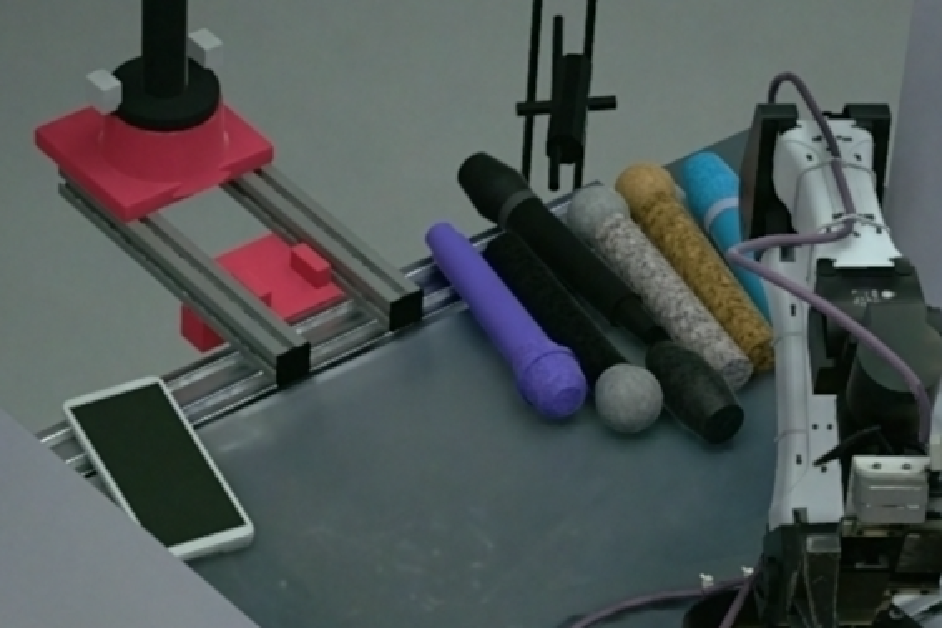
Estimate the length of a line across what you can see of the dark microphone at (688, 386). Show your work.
Physical span ≈ 9.4 cm
Opposite edges: (651, 348), (735, 433)
Apparent span = √((735 − 651)² + (433 − 348)²) = 120 px
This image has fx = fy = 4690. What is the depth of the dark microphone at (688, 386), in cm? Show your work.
Distance from the camera = focal length × physical span / apparent span = 4690 × 9.4 / 120 = 367.4 cm
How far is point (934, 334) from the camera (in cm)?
292.8
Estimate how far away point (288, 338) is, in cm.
351.8
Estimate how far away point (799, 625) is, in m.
2.978
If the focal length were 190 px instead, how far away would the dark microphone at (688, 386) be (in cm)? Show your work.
Distance from the camera = focal length × physical span / apparent span = 190 × 9.4 / 120 = 14.9 cm
